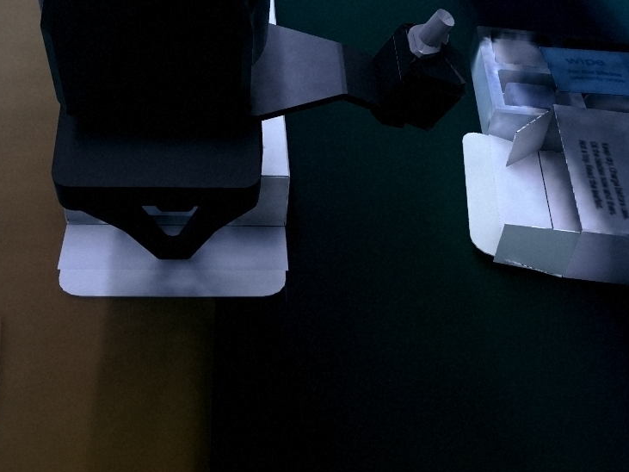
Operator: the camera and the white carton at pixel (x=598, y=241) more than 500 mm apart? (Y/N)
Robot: N
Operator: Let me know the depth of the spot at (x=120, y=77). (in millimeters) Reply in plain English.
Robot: Its depth is about 232 mm.
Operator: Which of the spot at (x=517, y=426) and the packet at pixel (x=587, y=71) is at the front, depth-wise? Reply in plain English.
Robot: It looks like the spot at (x=517, y=426) is nearer.
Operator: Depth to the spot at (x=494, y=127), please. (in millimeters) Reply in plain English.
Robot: Estimated at 464 mm.
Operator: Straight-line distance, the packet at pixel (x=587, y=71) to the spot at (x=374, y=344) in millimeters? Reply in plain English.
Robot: About 245 mm.
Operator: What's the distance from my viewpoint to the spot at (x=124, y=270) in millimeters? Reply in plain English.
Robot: That's 369 mm.
